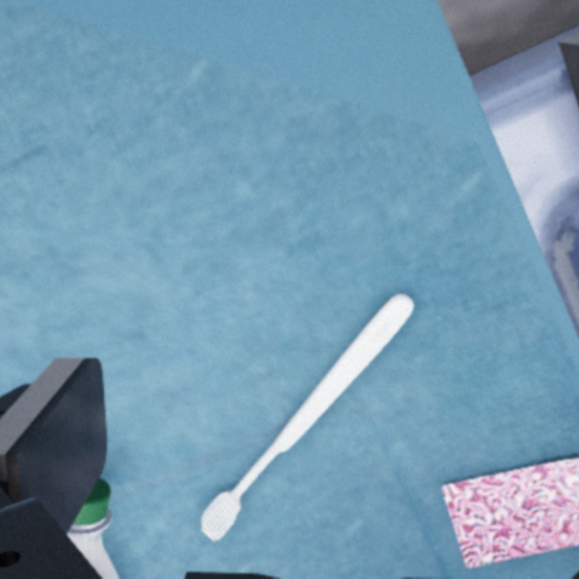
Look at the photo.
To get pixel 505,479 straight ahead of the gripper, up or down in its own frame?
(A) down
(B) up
A
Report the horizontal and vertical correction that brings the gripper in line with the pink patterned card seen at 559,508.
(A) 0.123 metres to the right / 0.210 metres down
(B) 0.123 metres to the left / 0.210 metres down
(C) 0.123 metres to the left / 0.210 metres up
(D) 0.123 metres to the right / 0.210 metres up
A
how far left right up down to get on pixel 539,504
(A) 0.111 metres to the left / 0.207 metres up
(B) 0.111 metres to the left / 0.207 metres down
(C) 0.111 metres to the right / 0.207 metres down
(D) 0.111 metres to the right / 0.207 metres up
C
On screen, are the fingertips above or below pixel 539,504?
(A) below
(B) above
B
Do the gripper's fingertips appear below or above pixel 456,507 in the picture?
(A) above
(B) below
A
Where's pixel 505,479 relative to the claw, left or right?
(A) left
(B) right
B
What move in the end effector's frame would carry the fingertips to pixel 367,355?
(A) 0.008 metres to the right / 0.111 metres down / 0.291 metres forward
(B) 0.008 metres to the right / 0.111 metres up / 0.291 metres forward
A
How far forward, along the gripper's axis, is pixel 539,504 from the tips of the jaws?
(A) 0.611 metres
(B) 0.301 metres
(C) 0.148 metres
B
